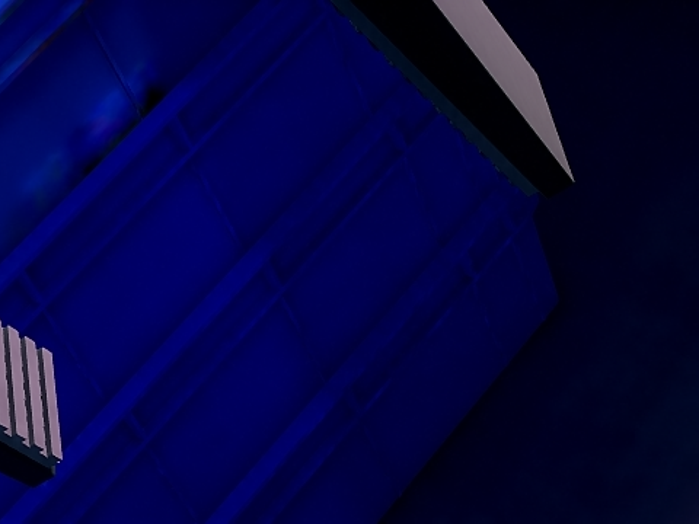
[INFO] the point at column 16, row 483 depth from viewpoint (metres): 1.3
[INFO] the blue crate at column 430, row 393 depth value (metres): 1.5
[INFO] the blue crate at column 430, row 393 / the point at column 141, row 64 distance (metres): 0.4
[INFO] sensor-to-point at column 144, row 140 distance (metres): 1.2
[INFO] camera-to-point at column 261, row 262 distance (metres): 1.3
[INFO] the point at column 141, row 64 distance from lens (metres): 1.3
